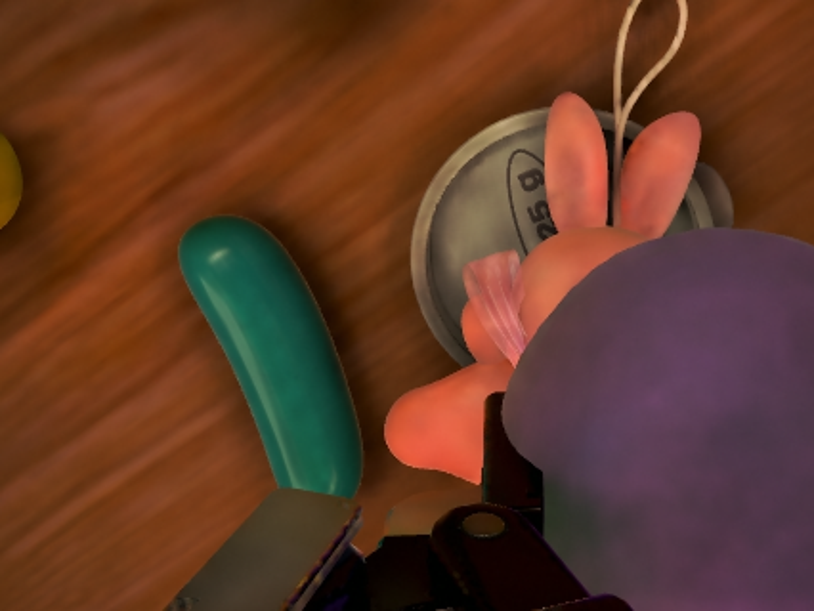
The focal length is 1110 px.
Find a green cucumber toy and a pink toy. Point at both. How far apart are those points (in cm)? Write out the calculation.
Green cucumber toy: at (299, 348), depth ~ 23.4 cm
Pink toy: at (505, 314), depth ~ 21.8 cm
Difference across the image ~ 4.4 cm
Depth difference = 23.4 - 21.8 = 1.6 cm
Distance = sqrt(difference across the image**2 + depth difference**2) = sqrt(4.4**2 + 1.6**2) = 4.7 cm
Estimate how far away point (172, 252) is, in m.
0.249
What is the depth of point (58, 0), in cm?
23.2
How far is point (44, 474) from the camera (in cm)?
26.7
